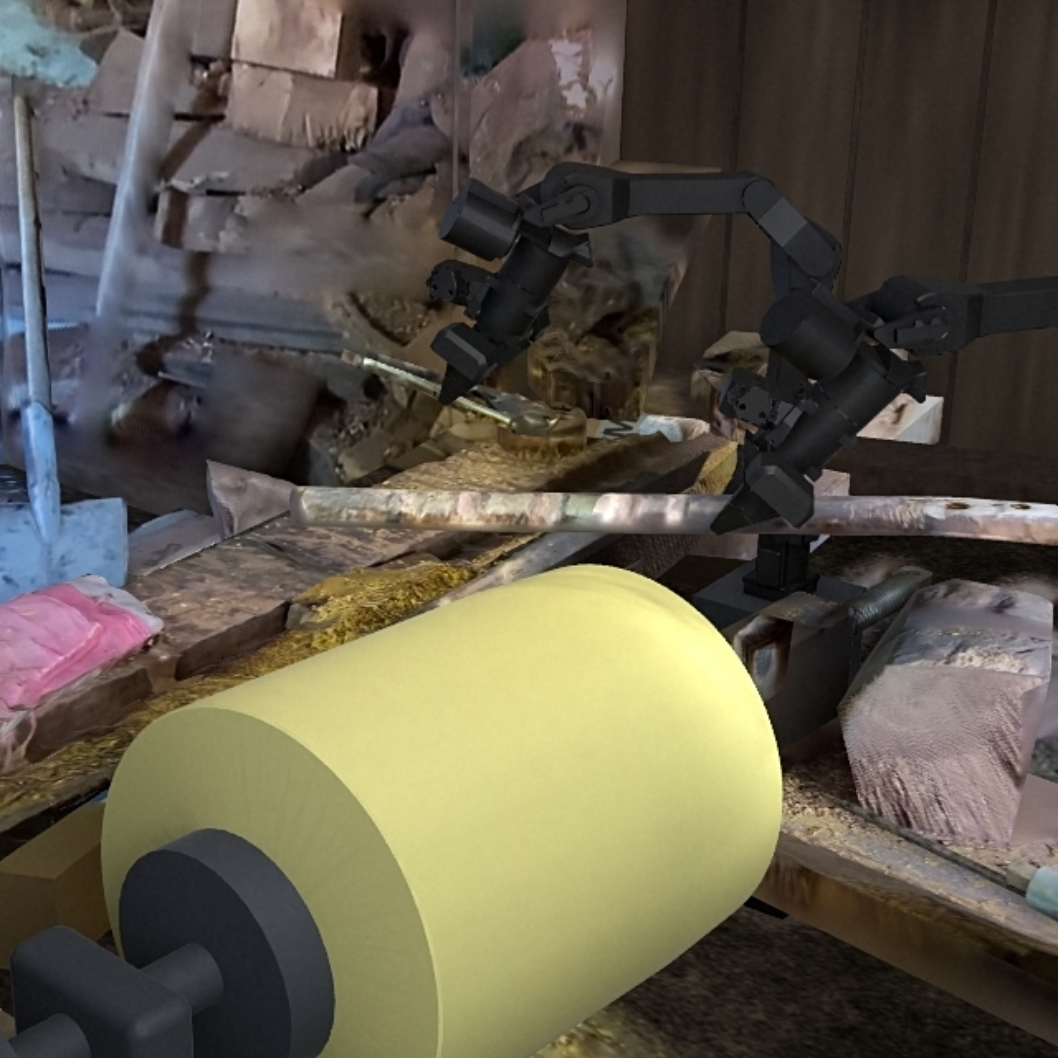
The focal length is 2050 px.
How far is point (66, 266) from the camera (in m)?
3.255
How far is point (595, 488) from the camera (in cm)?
252.6
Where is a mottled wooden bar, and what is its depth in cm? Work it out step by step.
Position in the image: (633, 516)
Endpoints: (289, 506), (717, 515)
Size in the image = √((717 - 289)² + (515 - 506)²) = 428 px
Actual size ≈ 38.2 cm
Distance from the camera = focal length · actual size / size in the image = 2050 · 38.2 / 428 = 183.0 cm
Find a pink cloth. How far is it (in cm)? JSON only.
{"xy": [90, 622], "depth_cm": 203.4}
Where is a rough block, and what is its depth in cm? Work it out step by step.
Position in the image: (976, 710)
Endpoints: (851, 682), (1038, 727)
Size in the image = √((1038 - 851)² + (727 - 682)²) = 192 px
Actual size ≈ 16.0 cm
Distance from the camera = focal length · actual size / size in the image = 2050 · 16.0 / 192 = 170.8 cm
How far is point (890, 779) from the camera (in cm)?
174.2
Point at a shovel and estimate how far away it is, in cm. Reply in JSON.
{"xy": [75, 529], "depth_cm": 299.8}
